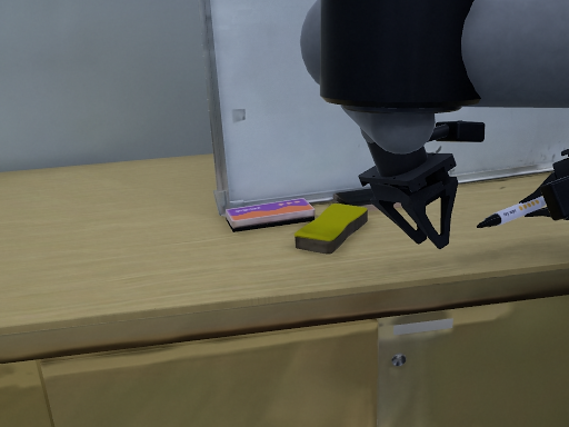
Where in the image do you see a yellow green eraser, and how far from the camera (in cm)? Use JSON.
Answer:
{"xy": [317, 239], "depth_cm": 87.4}

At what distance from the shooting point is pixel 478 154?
1.089 meters

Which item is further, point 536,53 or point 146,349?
point 146,349

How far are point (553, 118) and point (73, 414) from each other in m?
0.886

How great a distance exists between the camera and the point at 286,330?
807mm

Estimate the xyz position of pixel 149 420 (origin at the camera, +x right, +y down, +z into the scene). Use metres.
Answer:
(-0.172, 0.265, 0.822)

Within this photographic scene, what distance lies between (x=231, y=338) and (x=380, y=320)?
7.47 inches

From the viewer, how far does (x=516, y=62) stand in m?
0.300

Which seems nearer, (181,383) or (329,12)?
(329,12)

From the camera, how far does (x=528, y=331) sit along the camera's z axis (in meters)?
0.860

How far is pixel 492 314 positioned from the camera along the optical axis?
841 mm

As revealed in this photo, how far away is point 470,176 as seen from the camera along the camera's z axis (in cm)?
109.1

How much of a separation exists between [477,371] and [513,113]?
1.491 feet

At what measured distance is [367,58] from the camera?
0.305 meters

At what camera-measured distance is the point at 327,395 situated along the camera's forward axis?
33.40 inches

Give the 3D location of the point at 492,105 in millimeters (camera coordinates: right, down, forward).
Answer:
(106, -55, 327)

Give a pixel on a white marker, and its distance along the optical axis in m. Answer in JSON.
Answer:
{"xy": [508, 211], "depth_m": 0.818}

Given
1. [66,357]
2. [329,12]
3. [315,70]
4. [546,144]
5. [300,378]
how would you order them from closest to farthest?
1. [329,12]
2. [315,70]
3. [66,357]
4. [300,378]
5. [546,144]

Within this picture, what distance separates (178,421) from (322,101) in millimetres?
517
